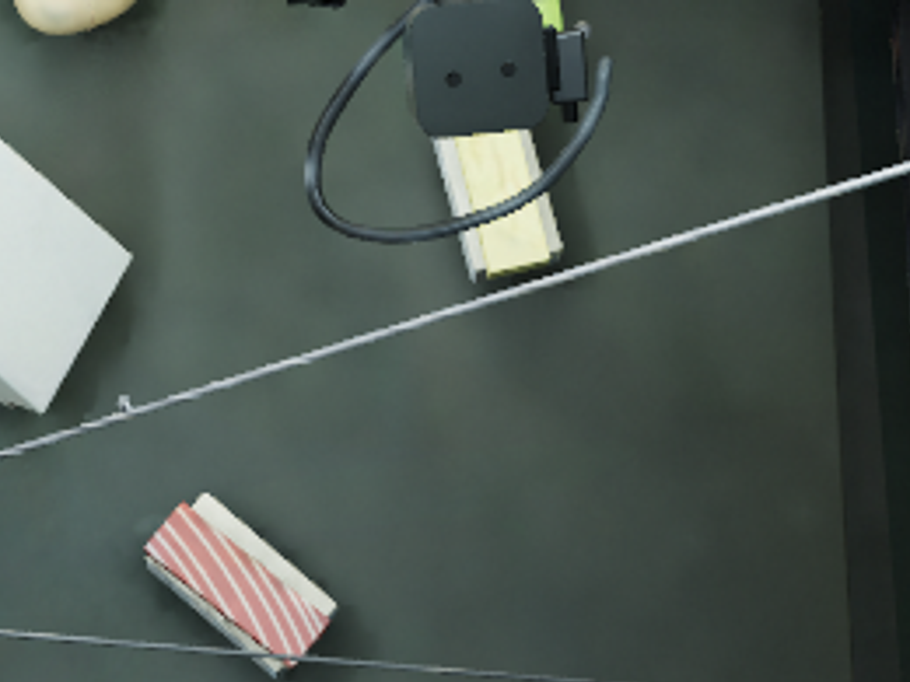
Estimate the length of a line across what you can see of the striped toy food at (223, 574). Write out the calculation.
Physical size ≈ 7.7 cm
Edge pixels: (161, 525), (313, 646)
Size in pixels = √((313 - 161)² + (646 - 525)²) = 194 px
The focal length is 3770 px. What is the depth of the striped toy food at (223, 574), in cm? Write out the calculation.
Distance from the camera = focal length × physical size / size in pixels = 3770 × 7.7 / 194 = 149.6 cm
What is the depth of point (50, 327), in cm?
151.2
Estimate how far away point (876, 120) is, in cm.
155.5
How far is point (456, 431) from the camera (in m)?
1.54
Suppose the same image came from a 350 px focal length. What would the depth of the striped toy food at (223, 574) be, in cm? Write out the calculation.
Distance from the camera = focal length × physical size / size in pixels = 350 × 7.7 / 194 = 13.9 cm
